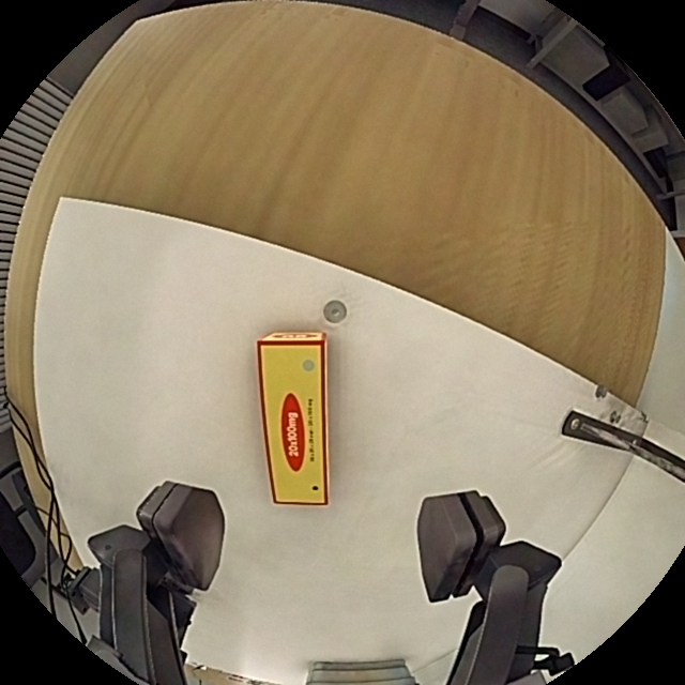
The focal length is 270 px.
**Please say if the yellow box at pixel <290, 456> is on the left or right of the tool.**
Left, no doubt.

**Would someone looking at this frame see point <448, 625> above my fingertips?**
No.

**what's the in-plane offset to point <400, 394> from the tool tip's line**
Move 3.9 cm to the right and 2.8 cm up.

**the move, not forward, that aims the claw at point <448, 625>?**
The offset is 14.3 cm to the right and 30.4 cm down.

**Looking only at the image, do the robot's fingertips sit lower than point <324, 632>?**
No.

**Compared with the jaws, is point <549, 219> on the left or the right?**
I'm going with right.

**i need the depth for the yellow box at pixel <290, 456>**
About 11.2 cm.

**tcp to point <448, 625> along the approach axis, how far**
Roughly 5.5 cm.

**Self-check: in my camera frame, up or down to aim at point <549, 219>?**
Up from the camera's view.

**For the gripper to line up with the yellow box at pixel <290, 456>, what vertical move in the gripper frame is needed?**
Around 0.9 cm up, I think.

